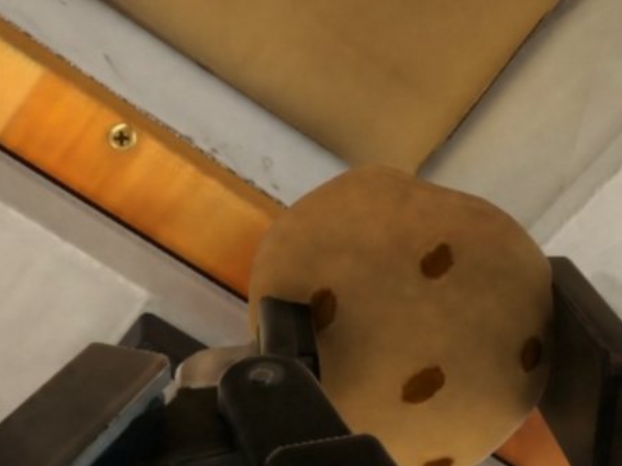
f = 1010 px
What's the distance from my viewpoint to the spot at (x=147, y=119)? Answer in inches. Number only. 9.5
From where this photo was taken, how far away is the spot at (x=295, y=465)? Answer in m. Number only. 0.097
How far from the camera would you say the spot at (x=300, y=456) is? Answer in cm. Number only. 9.8
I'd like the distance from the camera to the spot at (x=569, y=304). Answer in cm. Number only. 15.0
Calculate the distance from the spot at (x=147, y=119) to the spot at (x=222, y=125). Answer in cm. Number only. 4.1
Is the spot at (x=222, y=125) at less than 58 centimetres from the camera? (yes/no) yes
